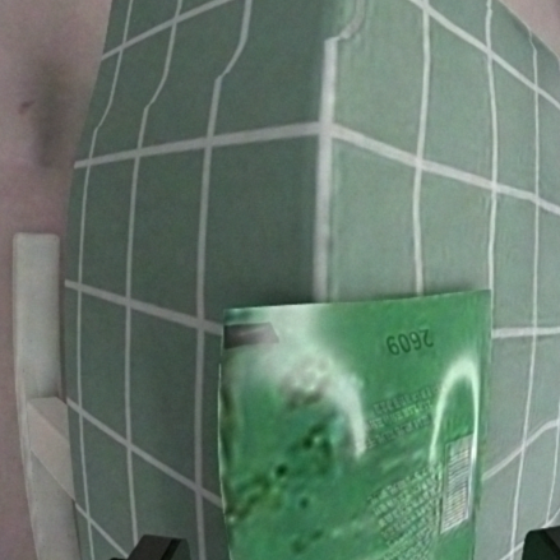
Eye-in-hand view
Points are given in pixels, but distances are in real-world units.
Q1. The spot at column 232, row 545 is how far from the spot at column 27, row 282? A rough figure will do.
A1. 0.71 m

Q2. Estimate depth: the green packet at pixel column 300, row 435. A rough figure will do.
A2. 0.10 m

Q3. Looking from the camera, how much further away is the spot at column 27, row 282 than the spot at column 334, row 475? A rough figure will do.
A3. 0.61 m

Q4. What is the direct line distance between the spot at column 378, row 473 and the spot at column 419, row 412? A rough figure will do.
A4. 0.02 m

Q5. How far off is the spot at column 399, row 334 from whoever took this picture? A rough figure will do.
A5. 0.12 m

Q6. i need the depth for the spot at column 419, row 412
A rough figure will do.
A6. 0.12 m

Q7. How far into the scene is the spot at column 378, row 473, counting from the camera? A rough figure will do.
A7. 0.11 m

